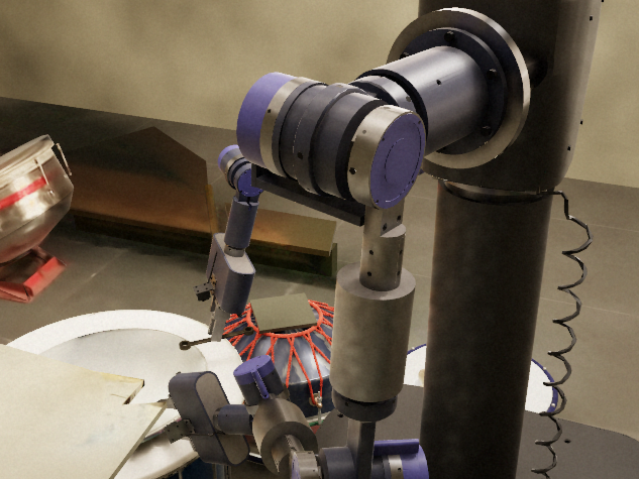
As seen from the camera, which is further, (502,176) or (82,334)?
(82,334)

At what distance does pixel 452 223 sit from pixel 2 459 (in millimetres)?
653

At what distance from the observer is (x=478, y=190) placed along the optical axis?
1.263m

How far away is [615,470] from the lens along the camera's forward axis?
1.671 m

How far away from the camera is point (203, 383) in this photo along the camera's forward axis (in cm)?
148.6

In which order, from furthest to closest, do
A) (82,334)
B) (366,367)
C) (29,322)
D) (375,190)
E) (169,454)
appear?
(29,322), (82,334), (169,454), (366,367), (375,190)

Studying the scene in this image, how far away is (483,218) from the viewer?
4.205 feet

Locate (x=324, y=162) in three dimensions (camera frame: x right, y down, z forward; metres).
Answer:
(0.004, -0.069, 0.865)

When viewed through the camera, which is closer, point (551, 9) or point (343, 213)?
point (343, 213)

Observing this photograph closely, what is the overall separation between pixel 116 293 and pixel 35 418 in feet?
6.482

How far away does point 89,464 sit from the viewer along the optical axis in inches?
39.53

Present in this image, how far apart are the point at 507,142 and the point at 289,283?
6.817 ft

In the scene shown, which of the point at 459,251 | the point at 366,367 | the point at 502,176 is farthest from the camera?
the point at 459,251

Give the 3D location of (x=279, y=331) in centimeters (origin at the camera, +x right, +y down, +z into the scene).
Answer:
(-9.3, 21.2, 220.8)

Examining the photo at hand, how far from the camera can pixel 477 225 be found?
128.9 cm

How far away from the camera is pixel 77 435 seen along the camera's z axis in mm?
1048

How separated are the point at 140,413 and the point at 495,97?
1.724 ft

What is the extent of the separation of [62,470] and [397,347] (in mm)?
376

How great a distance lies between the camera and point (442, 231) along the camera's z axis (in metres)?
1.338

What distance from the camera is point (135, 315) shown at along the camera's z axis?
198.9cm

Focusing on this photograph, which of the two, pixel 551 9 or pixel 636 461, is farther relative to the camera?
pixel 636 461

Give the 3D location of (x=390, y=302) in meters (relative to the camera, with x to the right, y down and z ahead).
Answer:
(0.067, 0.059, 0.909)

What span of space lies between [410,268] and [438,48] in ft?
7.146
